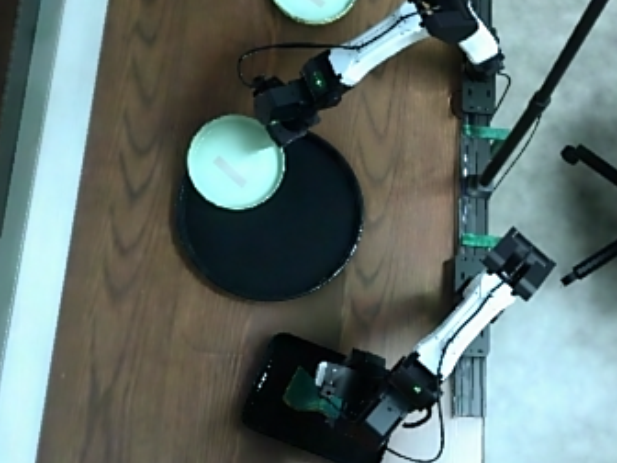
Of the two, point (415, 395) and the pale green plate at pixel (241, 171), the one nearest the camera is point (415, 395).
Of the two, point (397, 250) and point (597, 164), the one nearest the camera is point (397, 250).
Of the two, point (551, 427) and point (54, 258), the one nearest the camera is point (54, 258).
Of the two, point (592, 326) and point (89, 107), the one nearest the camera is point (89, 107).
